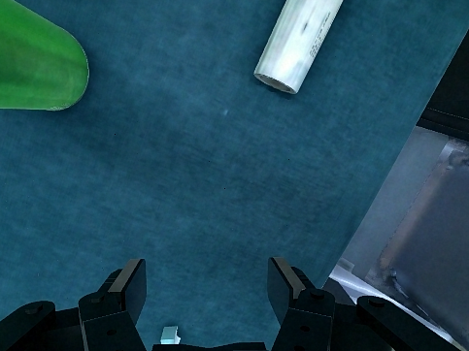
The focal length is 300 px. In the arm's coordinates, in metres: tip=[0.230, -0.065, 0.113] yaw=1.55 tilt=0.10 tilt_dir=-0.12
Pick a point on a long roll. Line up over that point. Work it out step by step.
Long roll: at (306, 14)
Spot straight below the gripper: (207, 201)
Error right in the picture ≈ 0.069 m
Error up in the picture ≈ 0.146 m
Picture right, in the arm's axes = (cos(yaw), sin(yaw)) = (cos(1.55), sin(1.55)) = (0.021, 1.000)
Picture up, in the arm's axes = (-sin(yaw), cos(yaw)) = (-1.000, 0.021)
Move = error right × picture right + error up × picture up = 0.069 × (0.021, 1.000) + 0.146 × (-1.000, 0.021) = (-0.145, 0.072) m
New position = tip + move = (0.230, -0.065) + (-0.145, 0.072) = (0.085, 0.007) m
Length of the move = √((-0.145)² + 0.072²) = 0.162 m
Already lined up (within 0.02 m)? 0.162 ≥ 0.02, so no
